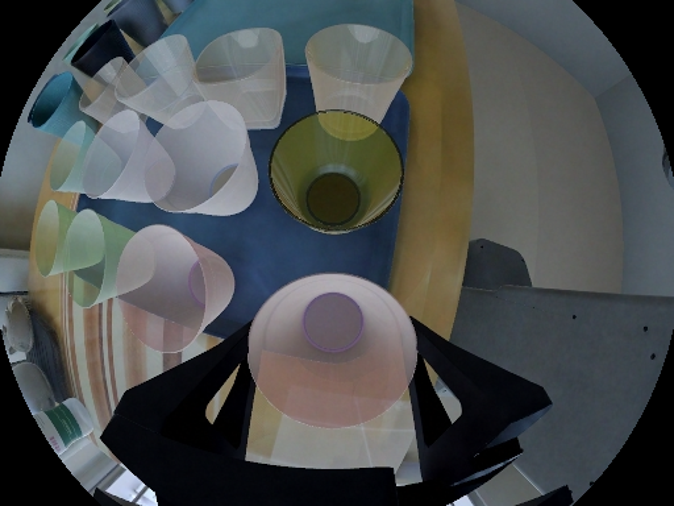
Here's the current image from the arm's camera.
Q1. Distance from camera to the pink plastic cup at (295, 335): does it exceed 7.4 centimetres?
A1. Yes

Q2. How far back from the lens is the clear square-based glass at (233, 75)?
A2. Around 16.4 centimetres

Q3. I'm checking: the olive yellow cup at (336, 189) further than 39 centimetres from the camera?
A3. No

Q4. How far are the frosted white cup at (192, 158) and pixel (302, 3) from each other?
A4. Around 29.9 centimetres

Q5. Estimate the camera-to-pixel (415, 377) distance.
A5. Around 9.2 centimetres

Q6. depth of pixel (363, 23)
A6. Around 20.5 centimetres

